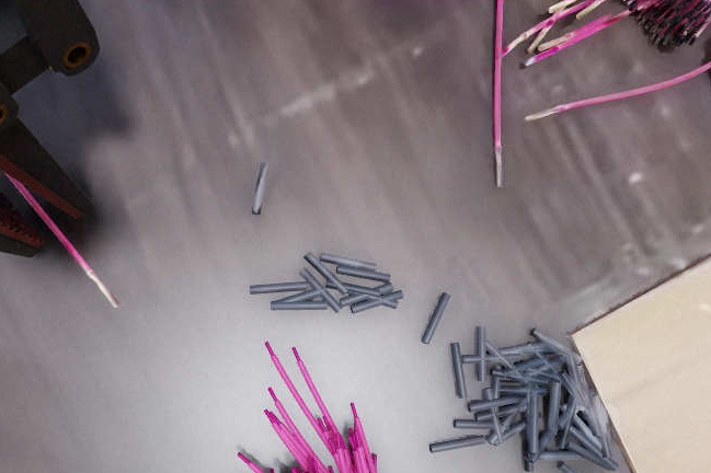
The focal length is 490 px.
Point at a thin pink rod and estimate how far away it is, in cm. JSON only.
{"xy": [61, 235], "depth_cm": 17.3}
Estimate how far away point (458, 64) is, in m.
0.195
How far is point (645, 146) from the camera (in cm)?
19.7
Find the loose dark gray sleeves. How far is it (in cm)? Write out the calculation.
Position in the image: (595, 442)
Endpoints: (535, 463), (538, 329)
Size in pixels = √((538 − 535)² + (463 − 329)²) = 134 px
Physical size ≈ 4.8 cm
Distance = focal length × physical size / size in pixels = 490 × 4.8 / 134 = 17.6 cm
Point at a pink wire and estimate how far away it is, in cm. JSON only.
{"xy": [500, 183], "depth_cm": 18.8}
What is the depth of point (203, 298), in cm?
17.7
